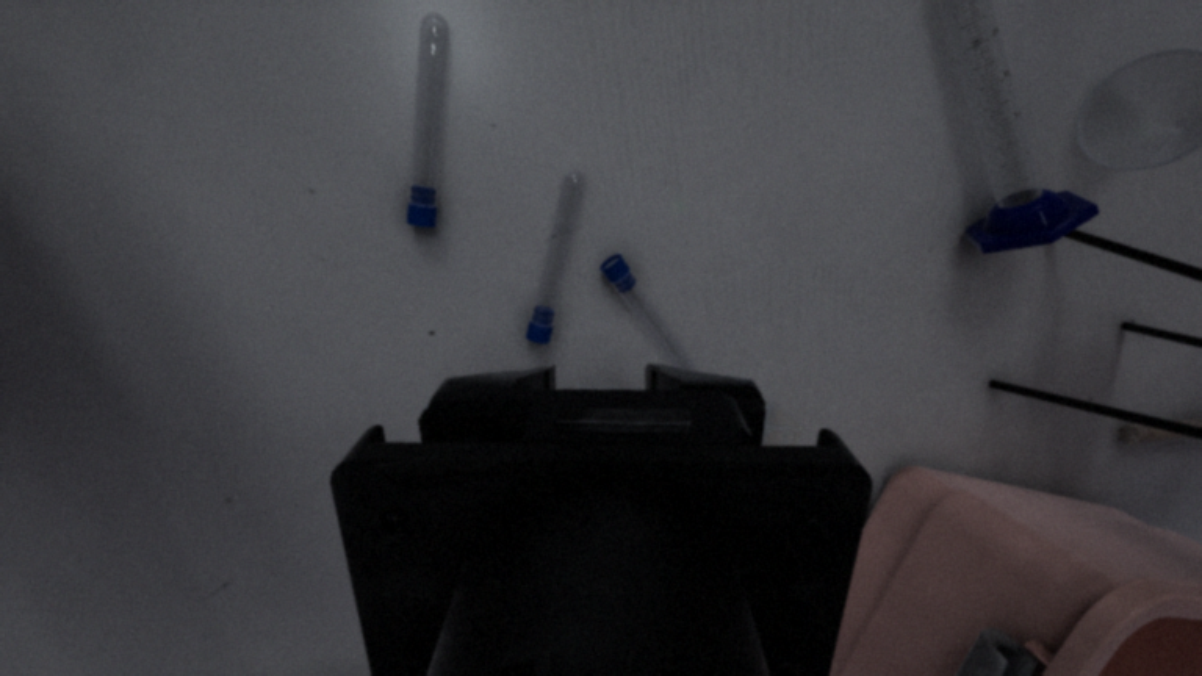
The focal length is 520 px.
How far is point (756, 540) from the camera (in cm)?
10.3
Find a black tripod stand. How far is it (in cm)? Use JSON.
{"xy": [1061, 401], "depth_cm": 31.9}
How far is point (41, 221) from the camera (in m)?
0.208
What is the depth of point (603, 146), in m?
0.249
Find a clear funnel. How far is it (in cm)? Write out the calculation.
Position in the image: (1168, 111)
Opposite edges: (1138, 58), (1138, 170)
Apparent size = 170 - 58 = 112 px
Physical size: about 6.0 cm
Depth = focal length * physical size / apparent size = 520 * 6.0 / 112 = 27.9 cm
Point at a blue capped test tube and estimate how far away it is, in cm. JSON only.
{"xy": [424, 116], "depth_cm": 21.7}
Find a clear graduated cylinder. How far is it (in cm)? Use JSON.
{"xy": [994, 89], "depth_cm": 25.8}
